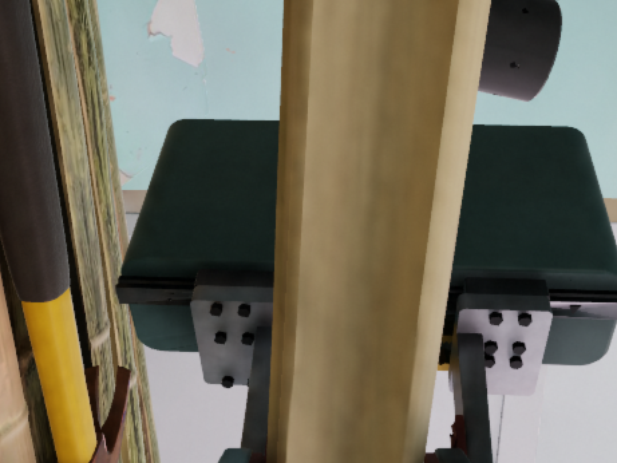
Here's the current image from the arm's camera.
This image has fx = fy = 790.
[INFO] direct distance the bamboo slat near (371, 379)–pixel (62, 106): 336 mm
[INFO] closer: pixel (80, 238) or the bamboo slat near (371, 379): the bamboo slat near (371, 379)
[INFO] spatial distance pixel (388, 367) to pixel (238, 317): 102 mm
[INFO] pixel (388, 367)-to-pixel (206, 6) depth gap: 996 mm
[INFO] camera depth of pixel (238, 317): 229 mm
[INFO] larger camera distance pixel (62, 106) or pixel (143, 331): pixel (62, 106)
